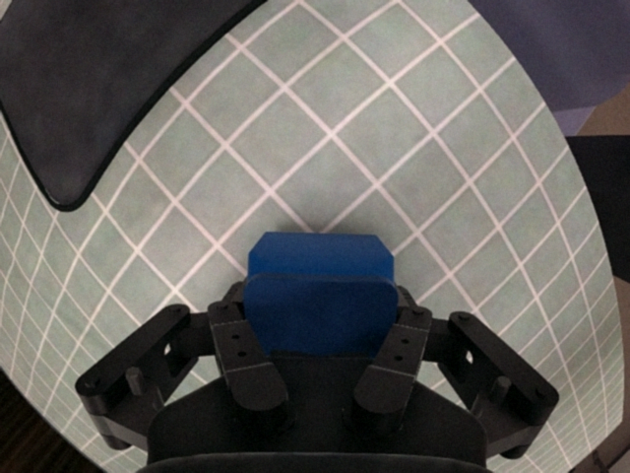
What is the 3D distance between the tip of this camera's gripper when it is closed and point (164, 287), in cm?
10.7

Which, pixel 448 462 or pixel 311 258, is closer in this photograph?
pixel 448 462

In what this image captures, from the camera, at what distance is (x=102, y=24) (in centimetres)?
13.2

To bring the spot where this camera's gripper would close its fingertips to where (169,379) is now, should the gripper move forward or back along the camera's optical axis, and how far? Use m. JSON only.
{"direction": "back", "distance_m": 0.066}

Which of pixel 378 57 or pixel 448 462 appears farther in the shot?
pixel 378 57

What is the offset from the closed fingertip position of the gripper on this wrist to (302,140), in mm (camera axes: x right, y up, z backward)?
(-9, 84, -4)

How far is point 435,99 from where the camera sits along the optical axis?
14.9 centimetres

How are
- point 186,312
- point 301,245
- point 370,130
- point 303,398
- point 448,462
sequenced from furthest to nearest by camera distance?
point 370,130 → point 301,245 → point 186,312 → point 303,398 → point 448,462

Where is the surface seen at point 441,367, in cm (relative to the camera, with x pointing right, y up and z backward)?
(5.2, -5.4, -10.4)

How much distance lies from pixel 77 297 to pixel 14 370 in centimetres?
26.7

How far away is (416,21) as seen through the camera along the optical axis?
0.137m

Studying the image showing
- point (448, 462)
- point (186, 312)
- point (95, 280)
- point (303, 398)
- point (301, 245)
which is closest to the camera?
point (448, 462)

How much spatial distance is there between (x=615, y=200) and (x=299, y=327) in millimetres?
354

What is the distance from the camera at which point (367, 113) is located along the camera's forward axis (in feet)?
0.499

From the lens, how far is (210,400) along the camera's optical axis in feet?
0.202

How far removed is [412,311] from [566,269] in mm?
179

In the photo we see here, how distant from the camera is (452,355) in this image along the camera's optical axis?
0.100 m

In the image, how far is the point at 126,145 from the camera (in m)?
0.155

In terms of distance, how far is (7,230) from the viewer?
0.565 feet

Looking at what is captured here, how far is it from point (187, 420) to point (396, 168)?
15.3cm

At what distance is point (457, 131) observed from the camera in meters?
0.153

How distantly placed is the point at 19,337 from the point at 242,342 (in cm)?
36.7

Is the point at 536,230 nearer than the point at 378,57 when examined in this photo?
No

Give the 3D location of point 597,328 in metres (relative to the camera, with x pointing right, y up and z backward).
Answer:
(0.291, -0.095, -0.189)

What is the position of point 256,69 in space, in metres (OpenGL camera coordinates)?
(-0.034, 0.096, -0.146)

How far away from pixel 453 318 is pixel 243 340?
0.077 meters

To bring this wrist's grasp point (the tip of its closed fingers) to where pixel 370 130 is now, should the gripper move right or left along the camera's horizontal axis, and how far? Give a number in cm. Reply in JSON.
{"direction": "right", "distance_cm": 2.9}
